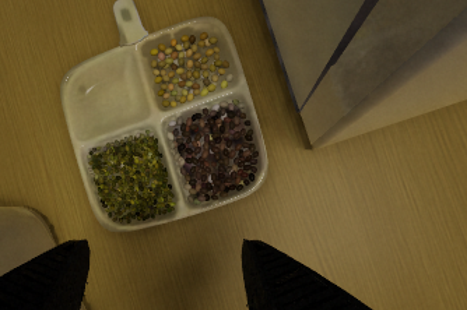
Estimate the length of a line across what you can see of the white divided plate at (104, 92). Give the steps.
Real size ≈ 16.7 cm
Opposite edges: (68, 131), (245, 81)
Apparent size = sqrt((245 - 68)^2 + (131 - 81)^2) = 184 px
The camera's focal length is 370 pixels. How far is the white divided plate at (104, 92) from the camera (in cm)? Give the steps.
Depth = focal length * real size / apparent size = 370 * 16.7 / 184 = 33.6 cm
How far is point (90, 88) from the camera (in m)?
0.36
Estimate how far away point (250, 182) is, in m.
0.33
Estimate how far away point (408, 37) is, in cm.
12.6
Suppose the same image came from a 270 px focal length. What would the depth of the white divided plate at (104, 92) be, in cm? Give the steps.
Depth = focal length * real size / apparent size = 270 * 16.7 / 184 = 24.5 cm
